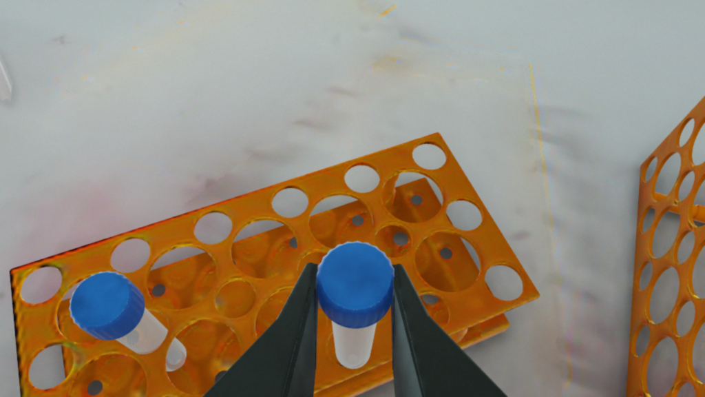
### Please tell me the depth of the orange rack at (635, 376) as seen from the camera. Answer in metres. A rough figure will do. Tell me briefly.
0.26 m or so.

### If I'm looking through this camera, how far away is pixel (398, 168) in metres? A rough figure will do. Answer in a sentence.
Pixel (398, 168) sits about 0.26 m away.

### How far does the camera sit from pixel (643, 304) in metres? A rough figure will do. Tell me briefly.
0.28 m or so.

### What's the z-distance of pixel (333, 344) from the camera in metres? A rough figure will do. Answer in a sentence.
Its depth is about 0.26 m.

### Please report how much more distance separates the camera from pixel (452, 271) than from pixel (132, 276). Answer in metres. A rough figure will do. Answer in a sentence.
Pixel (452, 271) is farther by 0.06 m.

